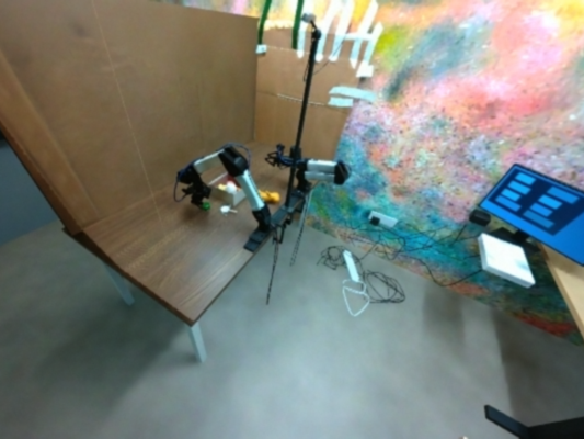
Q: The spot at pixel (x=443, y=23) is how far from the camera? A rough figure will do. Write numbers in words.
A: one hundred thirty-one centimetres
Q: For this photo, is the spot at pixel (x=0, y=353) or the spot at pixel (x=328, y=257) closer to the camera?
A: the spot at pixel (x=0, y=353)
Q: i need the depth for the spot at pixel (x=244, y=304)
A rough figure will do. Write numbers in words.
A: one hundred seventy centimetres
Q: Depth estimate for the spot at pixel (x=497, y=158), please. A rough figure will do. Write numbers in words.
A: one hundred fifty-three centimetres
